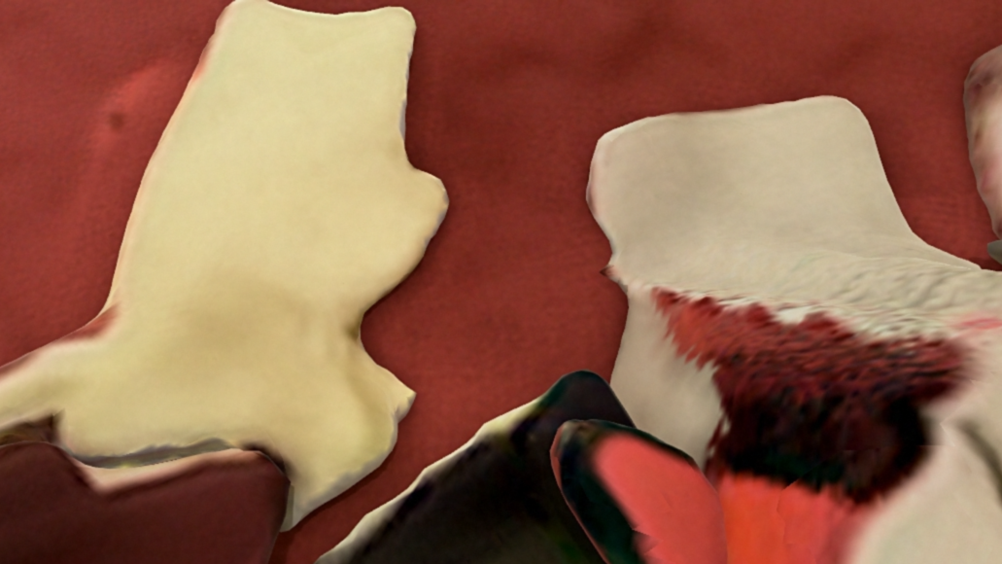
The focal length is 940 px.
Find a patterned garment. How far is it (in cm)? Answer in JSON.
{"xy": [674, 562], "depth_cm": 26.9}
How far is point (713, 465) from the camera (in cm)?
28.9
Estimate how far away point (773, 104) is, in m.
0.437
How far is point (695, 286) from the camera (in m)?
0.376
